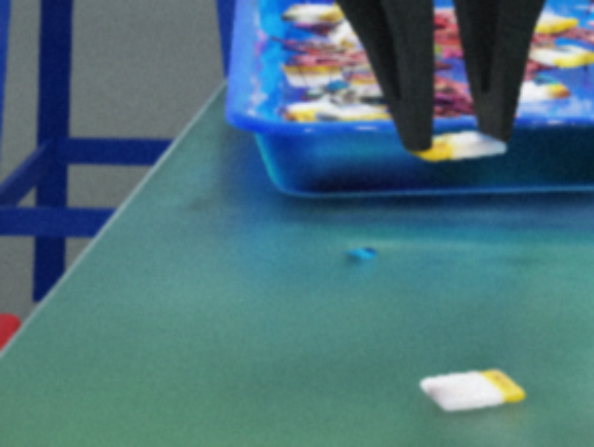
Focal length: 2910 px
### Depth to the surface at (x=218, y=292), please.
The camera is 91.7cm from the surface at (x=218, y=292).

### I want to know how far the surface at (x=164, y=402) is from the camera.
It's 81.8cm away.

### Judging by depth only, is the surface at (x=435, y=171) nearer to the viewer than the surface at (x=259, y=378)?
nope

### Distance from the surface at (x=435, y=171) to the surface at (x=164, y=402)?
Roughly 22.3cm.

### Find the depth of the surface at (x=218, y=187).
103.8cm, roughly.

### What distance separates the surface at (x=105, y=351) from the camera?
86.4cm or so.

### Along the viewing direction, how far away is the surface at (x=500, y=158)?
101.0cm, roughly.

